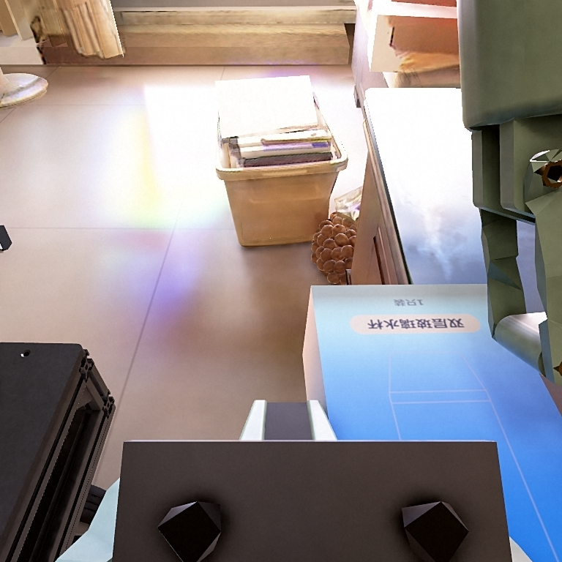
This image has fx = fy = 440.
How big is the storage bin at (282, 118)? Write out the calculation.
True size ~ 47.8 cm
Edges: (276, 77), (286, 244)
Size in the image = sqrt((286 - 276)**2 + (244 - 77)**2) = 167 px
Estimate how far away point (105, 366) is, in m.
0.908
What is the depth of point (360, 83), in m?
1.693
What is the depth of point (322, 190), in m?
1.041
